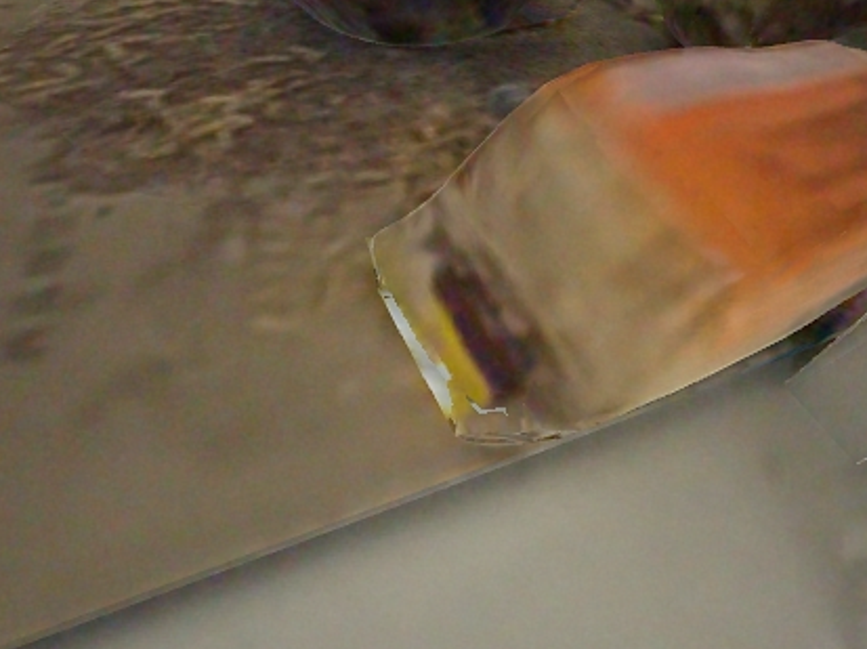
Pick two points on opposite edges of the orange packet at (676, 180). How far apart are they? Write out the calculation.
True size ≈ 4.6 cm
Endpoints: (615, 56), (761, 350)
Size in pixels = √((761 − 615)² + (350 − 56)²) = 328 px
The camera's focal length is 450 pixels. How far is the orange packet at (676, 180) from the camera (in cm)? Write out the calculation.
Distance = focal length × true size ÷ size in pixels = 450 × 4.6 ÷ 328 = 6.3 cm
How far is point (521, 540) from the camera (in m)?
0.072
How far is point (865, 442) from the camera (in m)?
0.081
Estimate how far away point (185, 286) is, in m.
0.090
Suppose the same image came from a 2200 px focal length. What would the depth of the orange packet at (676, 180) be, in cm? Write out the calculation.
Distance = focal length × true size ÷ size in pixels = 2200 × 4.6 ÷ 328 = 30.9 cm
